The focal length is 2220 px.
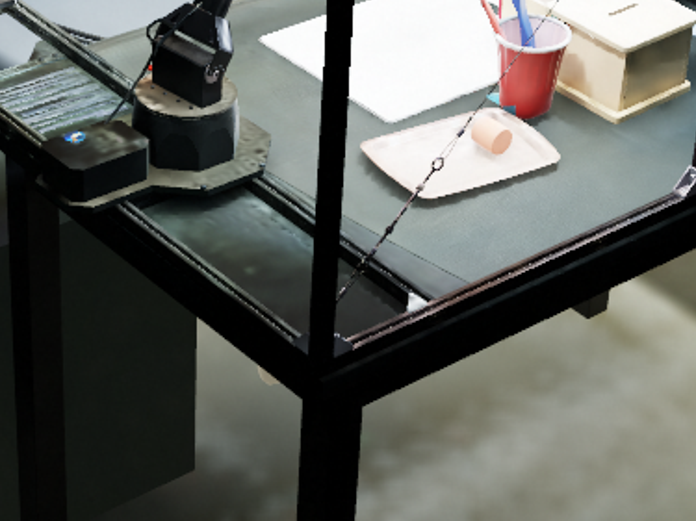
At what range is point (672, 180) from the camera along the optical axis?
2.773 m

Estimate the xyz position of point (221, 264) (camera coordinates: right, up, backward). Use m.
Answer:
(-0.146, -0.004, -2.570)

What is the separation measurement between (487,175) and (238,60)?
16.59 inches

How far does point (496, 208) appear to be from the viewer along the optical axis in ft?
8.851

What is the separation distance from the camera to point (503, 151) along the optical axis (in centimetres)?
279.4

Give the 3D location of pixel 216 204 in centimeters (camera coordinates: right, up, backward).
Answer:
(-15.9, 6.7, -267.5)

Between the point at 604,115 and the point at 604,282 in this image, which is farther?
the point at 604,115

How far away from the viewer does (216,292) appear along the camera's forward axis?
2.512 metres

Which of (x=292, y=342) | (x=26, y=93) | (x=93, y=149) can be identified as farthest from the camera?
(x=26, y=93)

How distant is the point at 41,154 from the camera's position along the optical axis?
2623 mm

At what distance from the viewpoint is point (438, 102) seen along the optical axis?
2.895 m

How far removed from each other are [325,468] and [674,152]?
668 millimetres

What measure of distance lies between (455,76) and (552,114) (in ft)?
0.480

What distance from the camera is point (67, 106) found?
9.349ft

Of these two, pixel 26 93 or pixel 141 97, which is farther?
pixel 26 93

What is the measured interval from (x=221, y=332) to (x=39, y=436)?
0.568 m

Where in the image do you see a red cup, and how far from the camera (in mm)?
(522, 91), 2843 mm

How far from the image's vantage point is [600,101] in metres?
2.901
